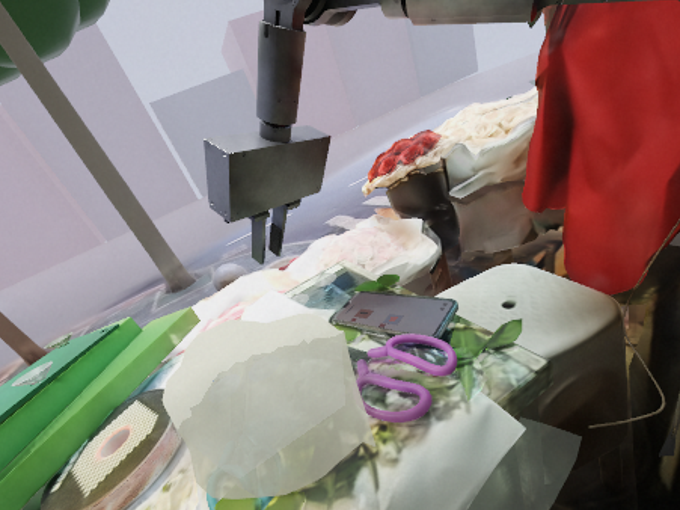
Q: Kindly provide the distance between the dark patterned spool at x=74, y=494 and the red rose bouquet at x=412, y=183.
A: 90.2 cm.
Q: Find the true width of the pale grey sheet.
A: 18.4 cm.
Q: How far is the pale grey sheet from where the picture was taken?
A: 29.3 cm.
